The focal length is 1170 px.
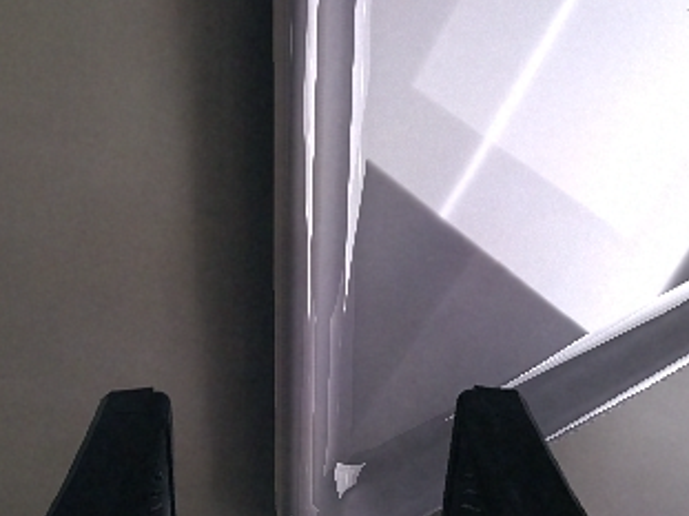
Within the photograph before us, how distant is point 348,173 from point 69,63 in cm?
6.4

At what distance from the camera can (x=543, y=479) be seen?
109 millimetres

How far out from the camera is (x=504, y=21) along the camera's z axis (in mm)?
222

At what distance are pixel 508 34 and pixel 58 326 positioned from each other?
0.100m

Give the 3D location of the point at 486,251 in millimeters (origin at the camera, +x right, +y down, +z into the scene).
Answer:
(31, -1, 261)

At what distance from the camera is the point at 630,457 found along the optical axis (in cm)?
38.1

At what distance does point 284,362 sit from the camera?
225mm

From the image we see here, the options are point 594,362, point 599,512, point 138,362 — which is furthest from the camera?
point 599,512

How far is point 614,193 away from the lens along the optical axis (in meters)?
0.281

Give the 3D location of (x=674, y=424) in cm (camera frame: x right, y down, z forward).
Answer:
(10.7, 5.4, 38.8)

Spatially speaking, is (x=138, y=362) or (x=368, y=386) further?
(x=368, y=386)

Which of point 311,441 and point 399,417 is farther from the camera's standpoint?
point 399,417

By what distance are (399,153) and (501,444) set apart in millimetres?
118

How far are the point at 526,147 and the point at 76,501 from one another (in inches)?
6.45

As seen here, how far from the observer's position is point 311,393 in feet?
0.768

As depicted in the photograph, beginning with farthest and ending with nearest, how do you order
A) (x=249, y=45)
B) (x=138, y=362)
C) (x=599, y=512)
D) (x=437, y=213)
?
(x=599, y=512) → (x=437, y=213) → (x=138, y=362) → (x=249, y=45)

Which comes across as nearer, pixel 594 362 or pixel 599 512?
pixel 594 362

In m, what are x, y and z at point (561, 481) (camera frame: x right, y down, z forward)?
(0.020, 0.021, 0.109)

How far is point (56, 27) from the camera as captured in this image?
6.60 inches

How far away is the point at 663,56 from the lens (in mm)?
261

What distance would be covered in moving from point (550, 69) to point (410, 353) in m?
0.070

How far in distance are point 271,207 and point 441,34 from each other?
44 millimetres

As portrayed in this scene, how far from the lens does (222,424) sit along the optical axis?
0.796ft
